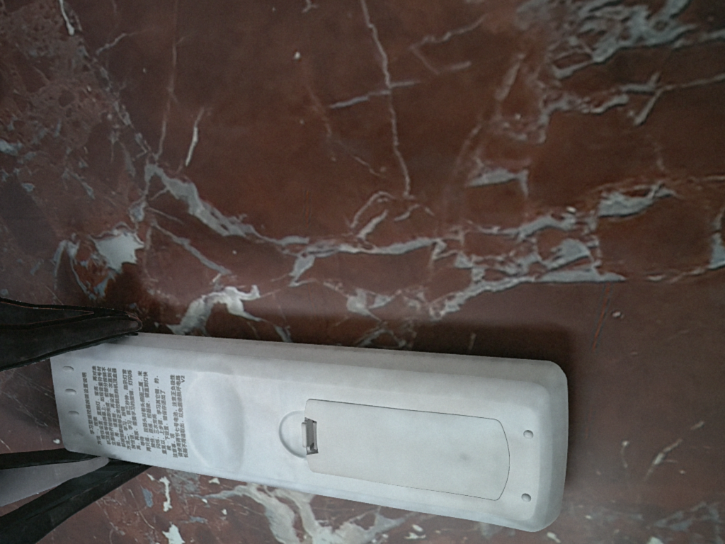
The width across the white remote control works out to 4.8cm.
